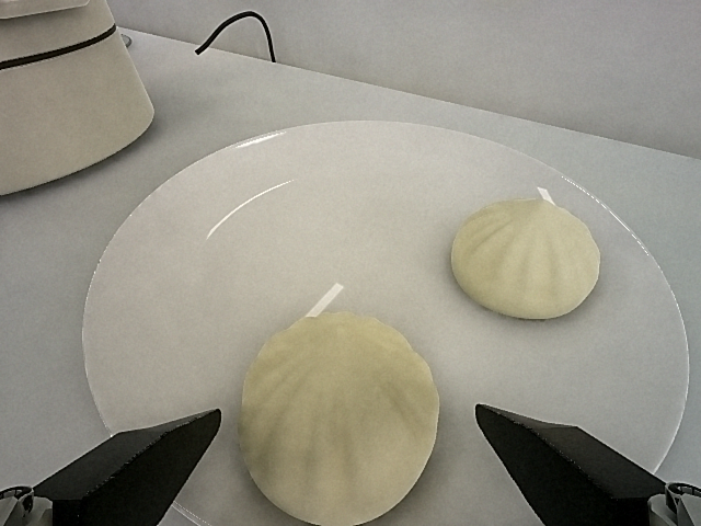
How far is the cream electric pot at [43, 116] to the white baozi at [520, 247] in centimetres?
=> 36.3 centimeters.
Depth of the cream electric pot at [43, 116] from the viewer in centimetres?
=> 25.6 centimeters.
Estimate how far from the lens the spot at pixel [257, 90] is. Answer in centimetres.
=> 46.1 centimeters.
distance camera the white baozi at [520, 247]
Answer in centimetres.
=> 16.2 centimeters.
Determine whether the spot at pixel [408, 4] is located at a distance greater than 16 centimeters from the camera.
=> Yes.
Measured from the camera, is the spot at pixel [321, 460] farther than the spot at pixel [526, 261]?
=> No.
